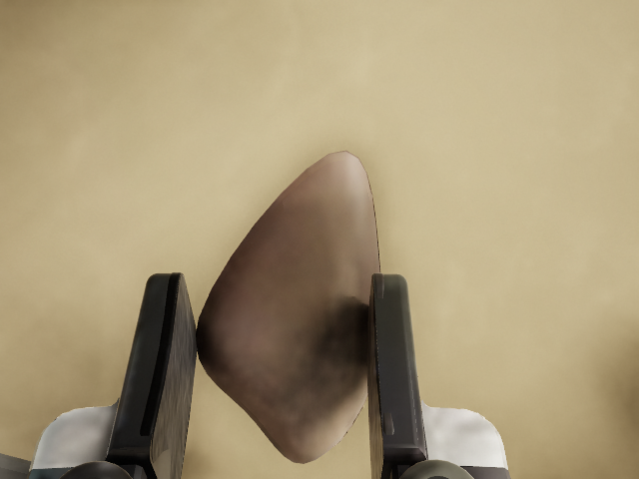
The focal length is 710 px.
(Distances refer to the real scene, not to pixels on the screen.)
Determine the distance from pixel (375, 107) to pixel (253, 329). -> approximately 5.4cm
What's the distance to pixel (599, 0) from the camera position? -> approximately 14.6cm
Pixel (64, 380) and pixel (137, 436): which is further from the camera? -> pixel (64, 380)
how far away is pixel (137, 436) from pixel (599, 0) -> approximately 12.2cm
What's the as-the-crow-flies distance from pixel (64, 380) to pixel (347, 427)? -> approximately 6.9cm
